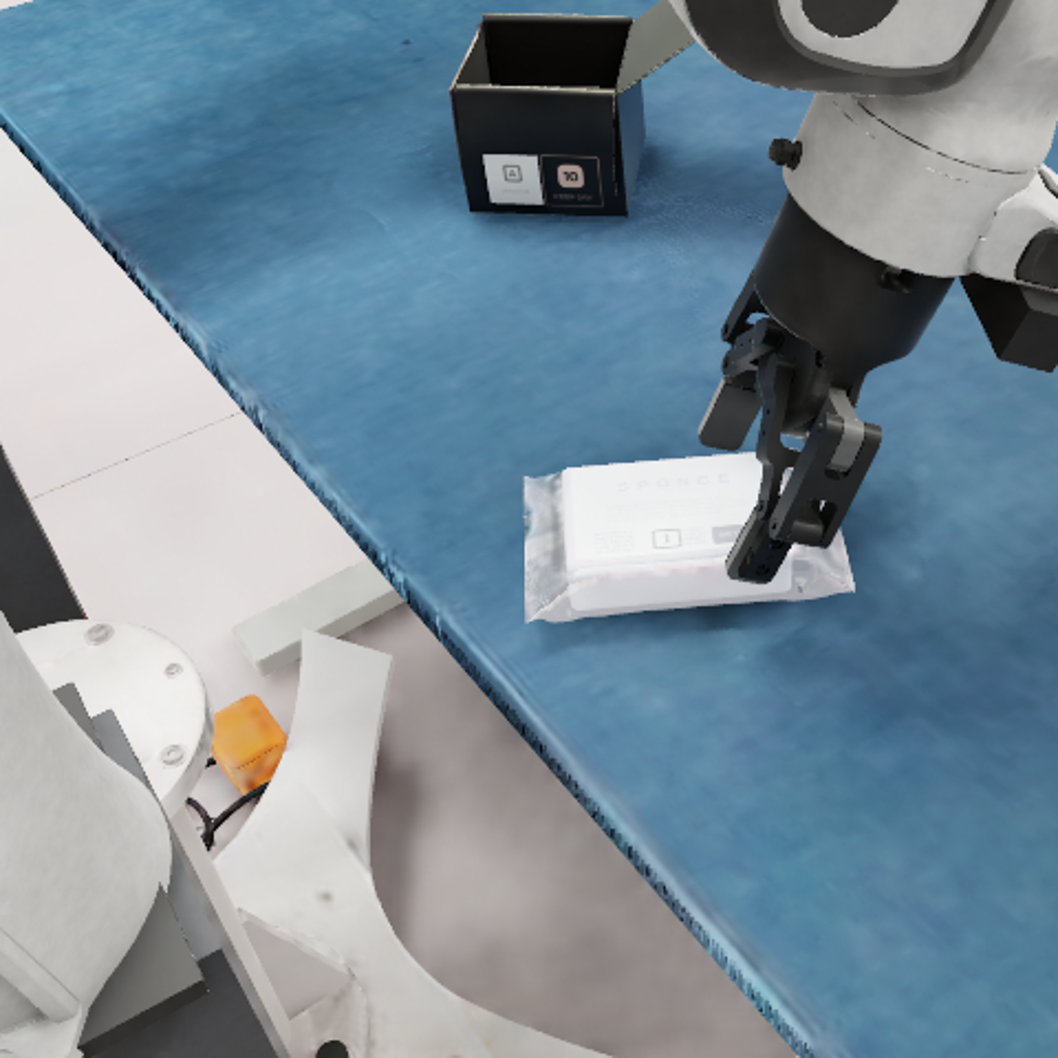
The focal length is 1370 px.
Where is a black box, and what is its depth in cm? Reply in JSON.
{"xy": [521, 111], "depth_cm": 83.0}
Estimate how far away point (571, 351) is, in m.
0.780
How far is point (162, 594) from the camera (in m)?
1.651
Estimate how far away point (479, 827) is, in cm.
140.0
